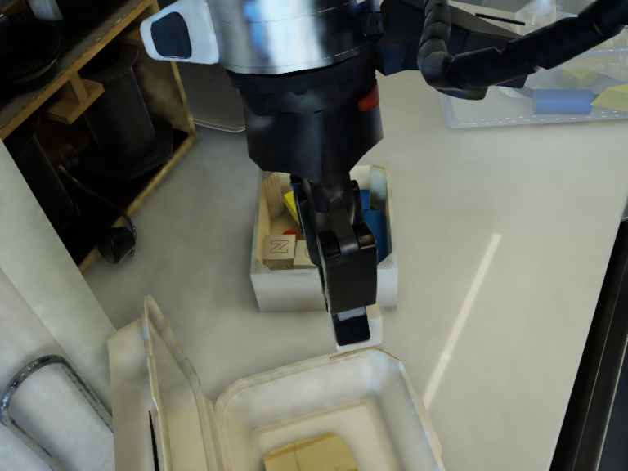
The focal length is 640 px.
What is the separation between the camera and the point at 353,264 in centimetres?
32.1

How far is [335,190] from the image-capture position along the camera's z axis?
1.087 ft

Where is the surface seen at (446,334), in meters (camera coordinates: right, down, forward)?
(0.119, 0.089, 0.574)

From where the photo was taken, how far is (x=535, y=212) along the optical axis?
0.654m

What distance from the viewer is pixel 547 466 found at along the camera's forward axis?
496 mm

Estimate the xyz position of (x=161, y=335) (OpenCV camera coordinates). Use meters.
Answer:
(-0.101, 0.067, 0.425)

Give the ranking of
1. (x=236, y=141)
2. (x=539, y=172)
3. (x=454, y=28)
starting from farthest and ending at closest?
(x=236, y=141) > (x=539, y=172) > (x=454, y=28)

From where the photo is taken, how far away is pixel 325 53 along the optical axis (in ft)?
0.953

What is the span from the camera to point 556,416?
52.0 cm

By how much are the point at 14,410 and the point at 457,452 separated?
327 mm

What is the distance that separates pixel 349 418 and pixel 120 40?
1.405 feet

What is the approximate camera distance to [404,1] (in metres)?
0.366

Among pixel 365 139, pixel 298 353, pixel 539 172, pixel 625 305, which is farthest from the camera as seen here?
pixel 539 172

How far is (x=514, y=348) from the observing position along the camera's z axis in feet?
1.838

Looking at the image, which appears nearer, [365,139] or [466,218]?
[365,139]

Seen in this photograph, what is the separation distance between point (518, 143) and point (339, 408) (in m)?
0.371

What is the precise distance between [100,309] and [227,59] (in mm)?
223

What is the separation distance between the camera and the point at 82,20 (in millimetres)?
579

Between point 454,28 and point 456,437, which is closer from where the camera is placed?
point 454,28

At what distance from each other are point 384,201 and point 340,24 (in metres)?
0.368

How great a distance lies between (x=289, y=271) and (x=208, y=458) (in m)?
0.170

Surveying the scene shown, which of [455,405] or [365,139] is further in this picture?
[455,405]

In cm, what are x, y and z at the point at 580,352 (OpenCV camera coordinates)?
(23.1, 10.2, 55.3)
